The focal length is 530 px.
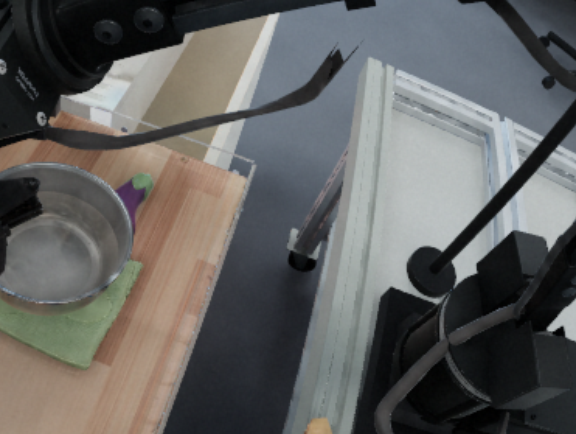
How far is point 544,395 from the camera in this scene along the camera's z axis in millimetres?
293

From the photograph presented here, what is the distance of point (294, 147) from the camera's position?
1.30 metres

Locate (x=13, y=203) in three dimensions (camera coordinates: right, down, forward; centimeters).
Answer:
(-15.6, -0.8, 27.4)

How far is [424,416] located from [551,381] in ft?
0.41

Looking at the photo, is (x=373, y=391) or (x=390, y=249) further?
(x=390, y=249)

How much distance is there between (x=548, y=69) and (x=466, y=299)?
23.6 cm

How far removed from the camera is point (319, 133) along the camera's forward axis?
1358 millimetres

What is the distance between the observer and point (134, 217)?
436mm

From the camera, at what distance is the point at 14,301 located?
30.4 centimetres

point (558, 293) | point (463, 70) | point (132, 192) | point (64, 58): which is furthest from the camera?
point (463, 70)

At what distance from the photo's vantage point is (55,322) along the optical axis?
0.36 meters

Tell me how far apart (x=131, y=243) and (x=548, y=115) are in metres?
1.87

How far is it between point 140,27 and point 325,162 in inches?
46.12

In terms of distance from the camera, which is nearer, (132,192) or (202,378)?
(132,192)

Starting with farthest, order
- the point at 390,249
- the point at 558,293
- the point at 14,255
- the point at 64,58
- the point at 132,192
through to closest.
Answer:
the point at 390,249, the point at 132,192, the point at 14,255, the point at 558,293, the point at 64,58

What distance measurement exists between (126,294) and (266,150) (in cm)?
90.1

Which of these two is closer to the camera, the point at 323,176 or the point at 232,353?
the point at 232,353

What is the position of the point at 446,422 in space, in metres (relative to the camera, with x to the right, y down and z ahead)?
(0.126, 0.156, 0.379)

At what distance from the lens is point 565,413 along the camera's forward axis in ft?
1.21

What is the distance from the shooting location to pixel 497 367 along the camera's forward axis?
0.32m

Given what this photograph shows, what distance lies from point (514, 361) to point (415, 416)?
0.11 meters

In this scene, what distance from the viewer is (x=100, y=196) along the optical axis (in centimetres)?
37.6

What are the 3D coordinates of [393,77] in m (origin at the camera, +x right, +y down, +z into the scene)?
(0.152, -0.193, 0.720)
